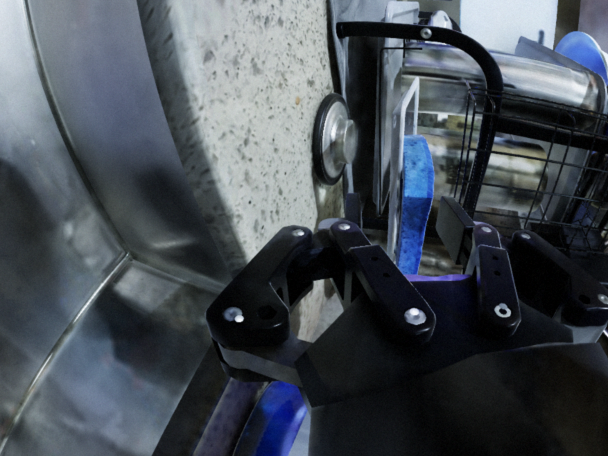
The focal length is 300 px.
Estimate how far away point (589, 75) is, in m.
0.219
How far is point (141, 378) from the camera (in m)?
0.142
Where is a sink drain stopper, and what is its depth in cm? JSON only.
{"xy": [328, 137], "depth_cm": 24.4}
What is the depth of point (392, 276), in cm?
8.7
